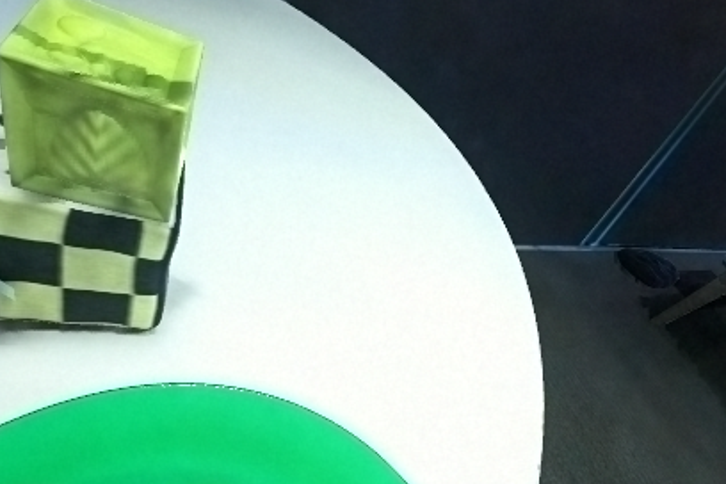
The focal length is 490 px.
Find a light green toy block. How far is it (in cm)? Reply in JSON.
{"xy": [111, 143], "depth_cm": 17.3}
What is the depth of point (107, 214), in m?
0.19
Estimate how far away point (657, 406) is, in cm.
161.5
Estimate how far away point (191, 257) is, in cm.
29.4
